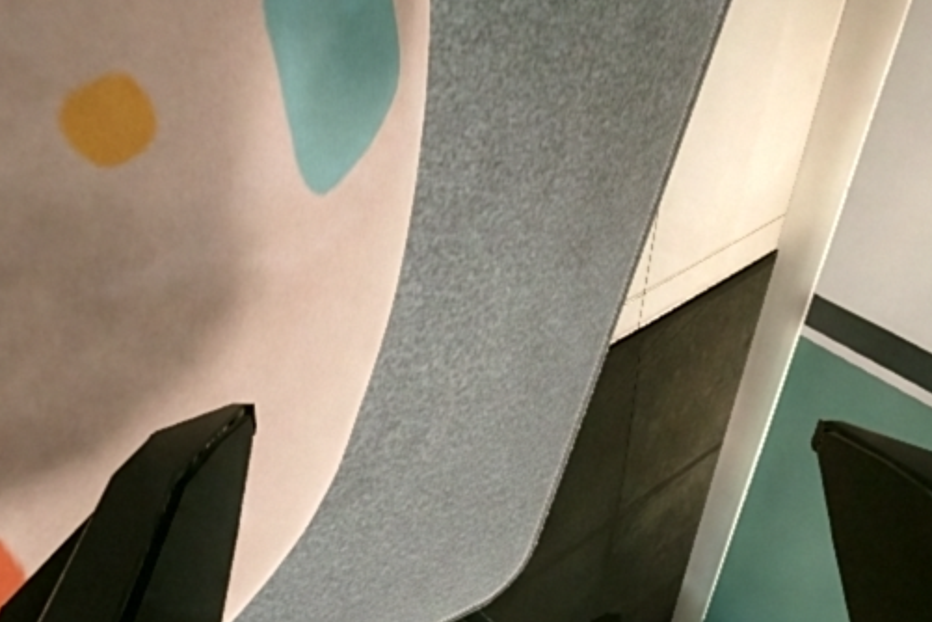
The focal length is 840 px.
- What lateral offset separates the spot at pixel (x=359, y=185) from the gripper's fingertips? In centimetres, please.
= left 3.0
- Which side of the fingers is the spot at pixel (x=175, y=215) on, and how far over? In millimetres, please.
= left 52
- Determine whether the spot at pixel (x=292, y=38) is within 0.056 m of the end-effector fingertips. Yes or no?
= no
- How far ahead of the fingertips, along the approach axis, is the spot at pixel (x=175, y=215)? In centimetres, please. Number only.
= 2.0
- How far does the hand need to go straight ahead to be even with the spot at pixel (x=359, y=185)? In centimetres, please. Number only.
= 6.9
